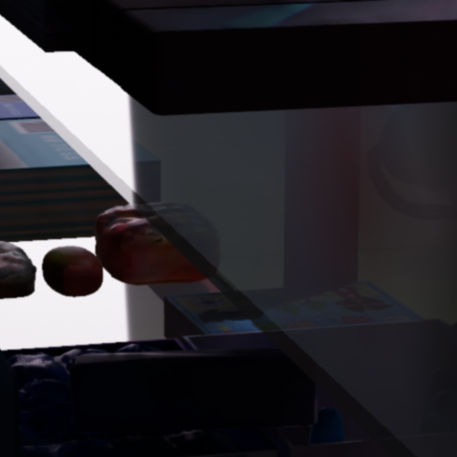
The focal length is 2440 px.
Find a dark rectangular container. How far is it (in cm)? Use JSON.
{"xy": [280, 392], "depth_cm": 102.4}
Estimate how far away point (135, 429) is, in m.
1.033
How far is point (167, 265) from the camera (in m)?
1.792
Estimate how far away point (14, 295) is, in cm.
176.3
